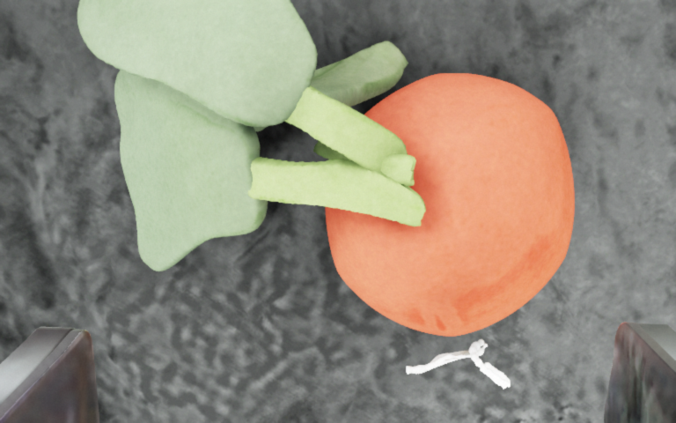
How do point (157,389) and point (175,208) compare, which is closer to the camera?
Point (175,208)
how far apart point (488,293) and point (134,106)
124 mm
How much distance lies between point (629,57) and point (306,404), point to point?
177 mm
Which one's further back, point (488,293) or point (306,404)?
Point (306,404)
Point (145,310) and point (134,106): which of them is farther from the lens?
Point (145,310)
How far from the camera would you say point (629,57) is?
235 mm
